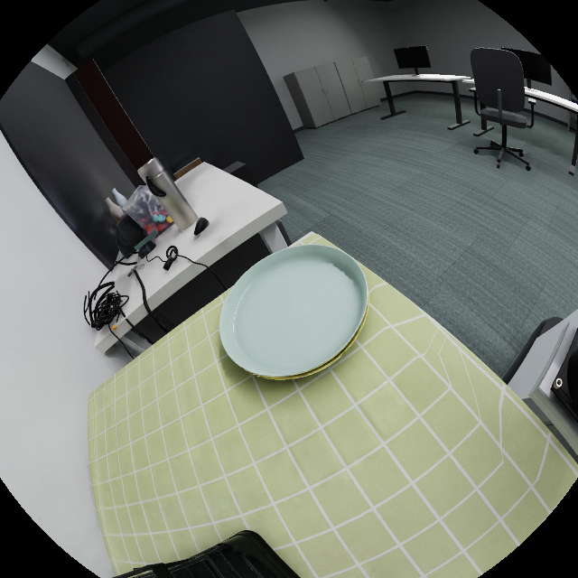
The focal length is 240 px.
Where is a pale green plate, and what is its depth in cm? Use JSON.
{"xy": [325, 305], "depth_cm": 26.9}
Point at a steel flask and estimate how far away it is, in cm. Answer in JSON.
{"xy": [153, 176], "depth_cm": 50.3}
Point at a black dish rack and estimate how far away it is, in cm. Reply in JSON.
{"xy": [222, 547], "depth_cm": 11.3}
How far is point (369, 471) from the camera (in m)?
0.154
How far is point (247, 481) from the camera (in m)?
0.180
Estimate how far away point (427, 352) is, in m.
0.201
